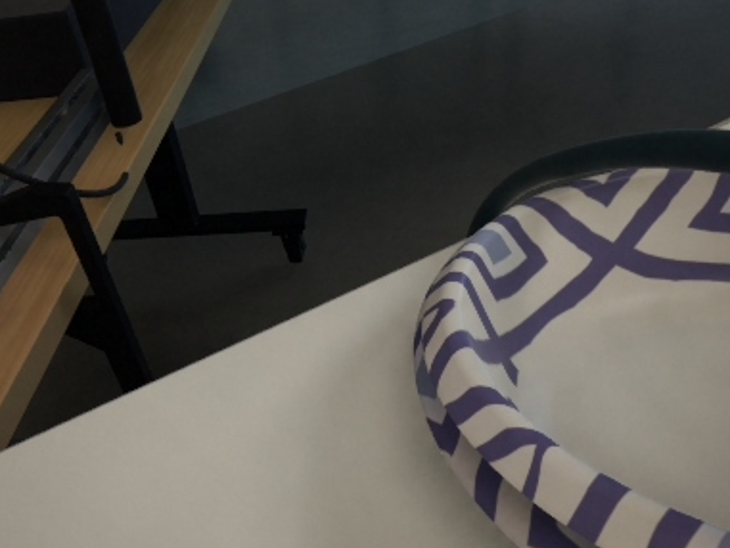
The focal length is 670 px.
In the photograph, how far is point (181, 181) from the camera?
1.486 meters

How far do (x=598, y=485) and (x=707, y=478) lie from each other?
0.196 feet

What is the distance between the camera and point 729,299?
0.207m

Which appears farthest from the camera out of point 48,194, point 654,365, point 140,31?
point 140,31

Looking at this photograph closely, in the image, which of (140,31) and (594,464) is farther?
(140,31)

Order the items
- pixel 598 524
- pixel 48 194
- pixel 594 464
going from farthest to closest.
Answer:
pixel 48 194
pixel 594 464
pixel 598 524

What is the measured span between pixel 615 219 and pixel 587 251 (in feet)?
0.042

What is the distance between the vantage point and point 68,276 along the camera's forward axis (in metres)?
0.461

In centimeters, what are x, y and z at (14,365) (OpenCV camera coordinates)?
(-21.9, 5.7, 39.6)

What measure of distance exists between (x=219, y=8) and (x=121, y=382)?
0.594 meters

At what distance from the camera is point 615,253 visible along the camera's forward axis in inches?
8.23

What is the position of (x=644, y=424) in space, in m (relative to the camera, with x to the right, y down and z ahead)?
(0.067, 0.037, 0.173)

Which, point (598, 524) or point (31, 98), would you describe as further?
point (31, 98)

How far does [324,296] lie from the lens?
5.214 ft

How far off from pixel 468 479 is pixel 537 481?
0.085 feet

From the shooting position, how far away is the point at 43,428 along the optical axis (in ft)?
4.345

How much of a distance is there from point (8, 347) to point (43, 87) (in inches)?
16.02

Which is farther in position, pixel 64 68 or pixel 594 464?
pixel 64 68

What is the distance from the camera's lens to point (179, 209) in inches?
60.38

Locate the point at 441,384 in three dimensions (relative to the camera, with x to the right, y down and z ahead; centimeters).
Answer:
(1.6, 2.3, 14.3)

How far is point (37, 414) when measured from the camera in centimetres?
135.3

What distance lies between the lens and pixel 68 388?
140.8 cm

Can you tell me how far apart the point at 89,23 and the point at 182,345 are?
100.8 centimetres
